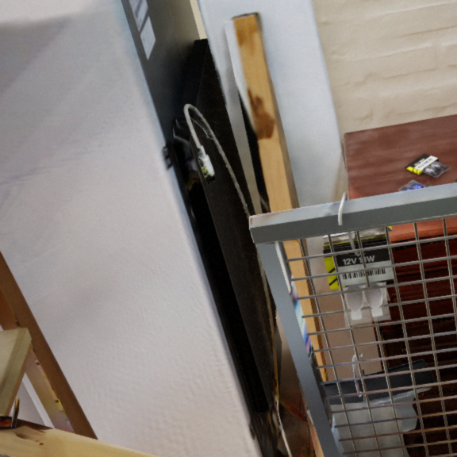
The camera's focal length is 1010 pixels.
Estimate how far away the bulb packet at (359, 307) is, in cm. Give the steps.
Real size: about 4.0 cm
Endpoints: (344, 310), (387, 303)
Size in pixels = sqrt((387 - 344)^2 + (310 - 303)^2) = 44 px
Distance = focal length * real size / size in pixels = 1010 * 4.0 / 44 = 91.8 cm
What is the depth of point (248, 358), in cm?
226.0
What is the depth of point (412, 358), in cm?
199.4
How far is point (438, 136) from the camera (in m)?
2.061
